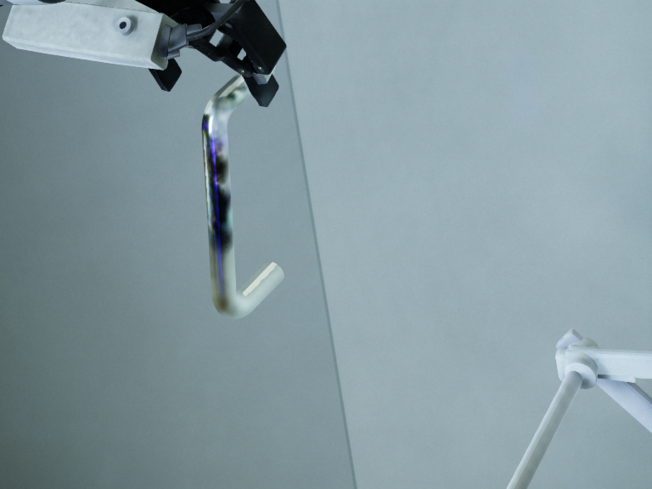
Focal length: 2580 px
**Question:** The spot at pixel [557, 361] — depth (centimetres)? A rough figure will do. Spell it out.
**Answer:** one hundred seventy-four centimetres

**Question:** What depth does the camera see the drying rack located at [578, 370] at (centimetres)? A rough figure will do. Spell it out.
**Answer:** one hundred seventy-two centimetres

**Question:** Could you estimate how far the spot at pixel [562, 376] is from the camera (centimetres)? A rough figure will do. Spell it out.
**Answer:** one hundred seventy-four centimetres

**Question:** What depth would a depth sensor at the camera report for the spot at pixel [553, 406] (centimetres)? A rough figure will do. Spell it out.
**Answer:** one hundred sixty-eight centimetres

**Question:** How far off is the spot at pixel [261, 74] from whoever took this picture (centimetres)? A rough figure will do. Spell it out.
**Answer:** one hundred eighty-eight centimetres

